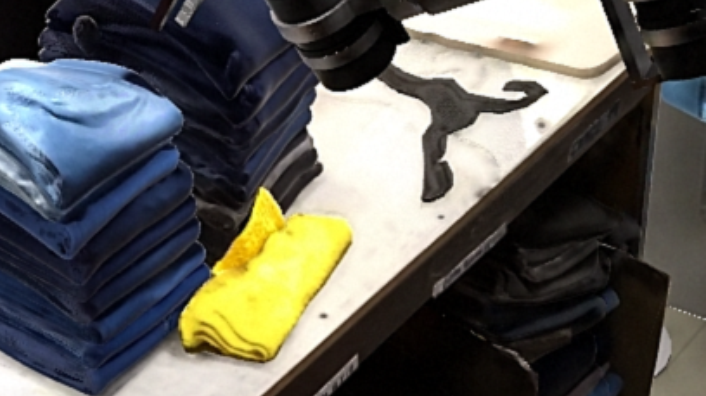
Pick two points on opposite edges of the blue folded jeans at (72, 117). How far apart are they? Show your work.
Actual size ≈ 15.0 cm
Endpoints: (17, 67), (127, 167)
Size in the image = √((127 - 17)² + (167 - 67)²) = 149 px
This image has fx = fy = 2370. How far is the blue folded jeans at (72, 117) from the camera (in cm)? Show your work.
Depth = focal length × actual size / size in the image = 2370 × 15.0 / 149 = 238.6 cm
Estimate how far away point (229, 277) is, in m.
2.404
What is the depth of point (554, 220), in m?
2.850
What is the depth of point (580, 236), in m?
2.879
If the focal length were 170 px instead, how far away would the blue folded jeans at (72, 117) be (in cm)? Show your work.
Depth = focal length × actual size / size in the image = 170 × 15.0 / 149 = 17.1 cm
